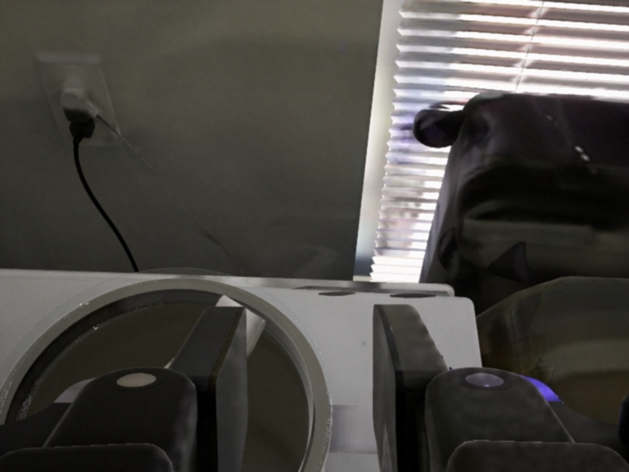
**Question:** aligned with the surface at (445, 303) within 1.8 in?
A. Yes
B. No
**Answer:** B. No

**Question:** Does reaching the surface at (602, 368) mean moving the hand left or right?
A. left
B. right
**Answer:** B. right

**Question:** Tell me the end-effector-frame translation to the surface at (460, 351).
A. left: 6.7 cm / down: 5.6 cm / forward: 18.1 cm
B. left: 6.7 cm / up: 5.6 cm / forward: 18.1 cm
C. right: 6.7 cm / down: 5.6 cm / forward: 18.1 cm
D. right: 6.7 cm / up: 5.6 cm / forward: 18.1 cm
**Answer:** C. right: 6.7 cm / down: 5.6 cm / forward: 18.1 cm

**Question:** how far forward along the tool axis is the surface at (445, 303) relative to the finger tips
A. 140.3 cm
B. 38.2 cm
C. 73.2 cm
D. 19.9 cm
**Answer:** D. 19.9 cm

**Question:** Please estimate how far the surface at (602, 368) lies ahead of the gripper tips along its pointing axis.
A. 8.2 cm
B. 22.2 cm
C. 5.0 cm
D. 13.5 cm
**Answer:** B. 22.2 cm

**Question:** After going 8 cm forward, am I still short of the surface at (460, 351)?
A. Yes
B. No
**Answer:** A. Yes

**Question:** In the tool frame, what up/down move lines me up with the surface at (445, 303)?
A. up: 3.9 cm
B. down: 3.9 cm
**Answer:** B. down: 3.9 cm

